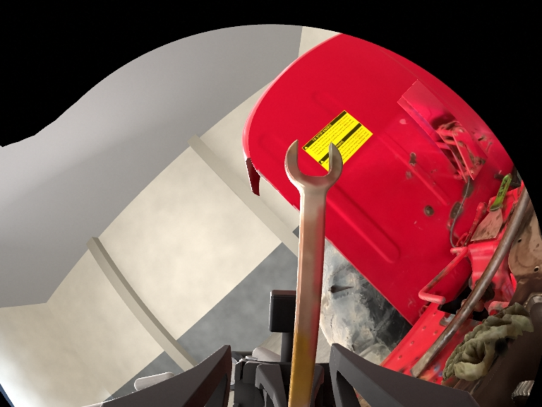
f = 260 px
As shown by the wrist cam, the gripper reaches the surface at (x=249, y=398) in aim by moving down.
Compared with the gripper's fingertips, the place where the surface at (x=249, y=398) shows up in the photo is lower.
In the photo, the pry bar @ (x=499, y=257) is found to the right of the gripper.
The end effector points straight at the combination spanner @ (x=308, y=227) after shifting 16 millimeters right and 56 millimeters up.
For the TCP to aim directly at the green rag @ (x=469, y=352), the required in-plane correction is 244 millimeters right and 124 millimeters down.
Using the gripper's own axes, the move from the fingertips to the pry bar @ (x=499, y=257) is 382 millimeters right, 40 millimeters down and 193 millimeters forward.
